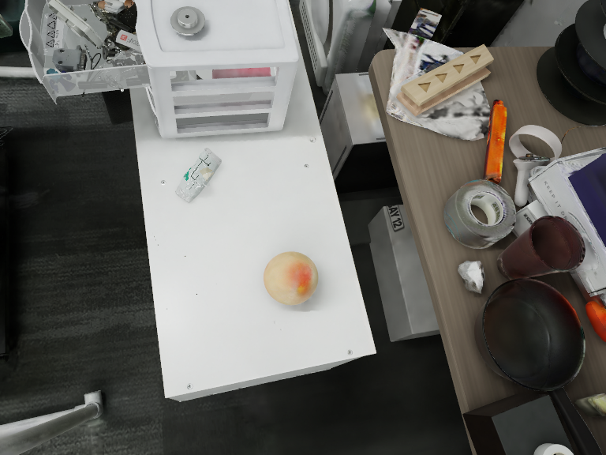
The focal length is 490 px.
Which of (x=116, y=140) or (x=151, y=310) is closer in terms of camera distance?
(x=151, y=310)

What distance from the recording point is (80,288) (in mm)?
1421

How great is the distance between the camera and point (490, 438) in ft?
2.34

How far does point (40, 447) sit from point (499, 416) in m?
1.15

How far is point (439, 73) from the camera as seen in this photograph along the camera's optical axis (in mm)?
939

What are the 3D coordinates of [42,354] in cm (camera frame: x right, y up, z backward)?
(-71.5, -34.7, -134.5)

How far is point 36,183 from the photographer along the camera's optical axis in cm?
150.5

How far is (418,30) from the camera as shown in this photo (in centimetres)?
101.5

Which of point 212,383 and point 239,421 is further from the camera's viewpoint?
point 239,421

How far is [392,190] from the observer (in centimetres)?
171.3

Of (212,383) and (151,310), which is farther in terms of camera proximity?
(151,310)

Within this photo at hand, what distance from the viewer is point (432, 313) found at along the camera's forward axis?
1.39m

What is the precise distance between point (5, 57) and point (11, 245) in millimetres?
665

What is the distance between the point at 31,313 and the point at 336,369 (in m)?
0.89

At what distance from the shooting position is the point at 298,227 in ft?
2.46

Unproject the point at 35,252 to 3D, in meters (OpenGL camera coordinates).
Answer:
(-0.781, -0.073, -1.434)

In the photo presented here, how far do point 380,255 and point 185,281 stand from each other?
3.073ft
